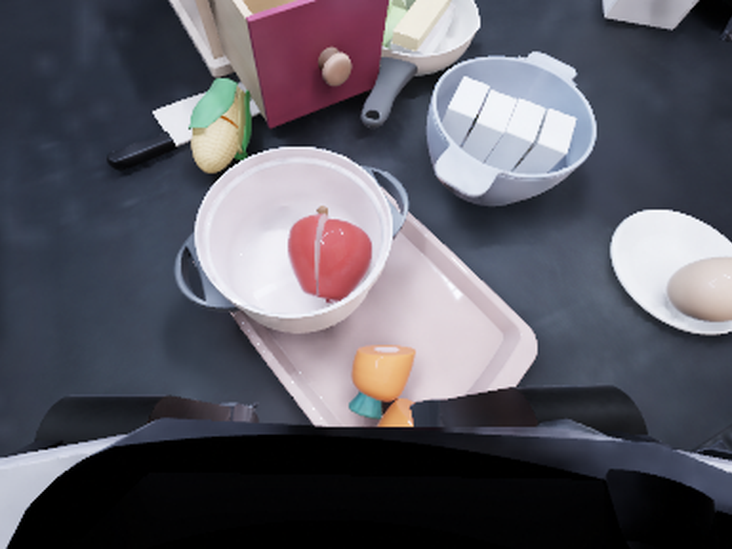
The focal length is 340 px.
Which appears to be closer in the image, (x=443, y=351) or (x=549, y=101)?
(x=443, y=351)

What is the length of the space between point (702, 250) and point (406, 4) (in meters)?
0.331

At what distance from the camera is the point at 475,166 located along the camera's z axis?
238 millimetres

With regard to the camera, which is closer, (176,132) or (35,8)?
(176,132)

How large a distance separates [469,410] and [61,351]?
262 mm

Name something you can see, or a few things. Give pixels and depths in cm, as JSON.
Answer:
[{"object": "egg", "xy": [700, 292], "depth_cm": 24.1}, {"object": "white pan", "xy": [397, 77], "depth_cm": 30.2}, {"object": "red fruit", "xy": [321, 241], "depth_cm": 20.1}, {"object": "cleaver", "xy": [178, 111], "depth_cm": 29.5}]

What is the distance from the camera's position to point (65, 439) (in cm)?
5.7

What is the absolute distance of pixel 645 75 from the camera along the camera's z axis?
37.9 cm

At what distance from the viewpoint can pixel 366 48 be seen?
28.0 cm

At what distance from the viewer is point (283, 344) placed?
9.02 inches

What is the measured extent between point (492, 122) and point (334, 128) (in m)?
0.134

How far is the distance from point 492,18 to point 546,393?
0.460 m

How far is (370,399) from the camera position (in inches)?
7.97

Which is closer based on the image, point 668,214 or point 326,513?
point 326,513

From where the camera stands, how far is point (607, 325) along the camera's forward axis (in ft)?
0.868

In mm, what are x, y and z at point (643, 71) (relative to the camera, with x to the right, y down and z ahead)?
(278, -207, 382)

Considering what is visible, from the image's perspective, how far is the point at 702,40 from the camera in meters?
0.410

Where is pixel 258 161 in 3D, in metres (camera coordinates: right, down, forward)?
(-0.072, -0.074, 0.218)
